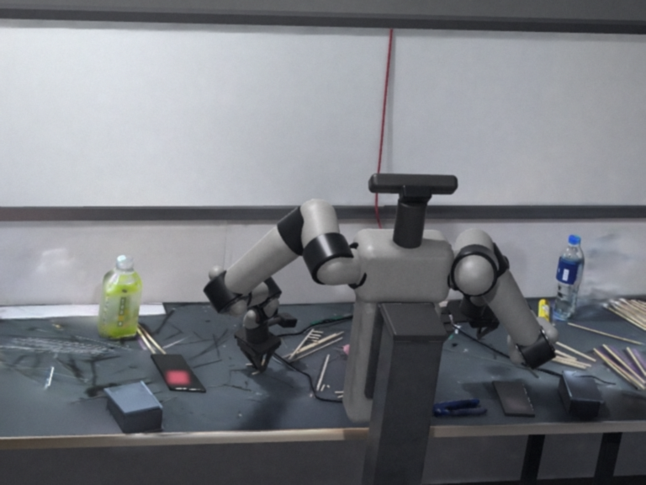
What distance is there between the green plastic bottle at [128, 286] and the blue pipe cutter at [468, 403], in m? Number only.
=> 0.86
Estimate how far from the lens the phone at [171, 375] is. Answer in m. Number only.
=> 4.07
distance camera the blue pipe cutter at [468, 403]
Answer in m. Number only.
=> 4.08
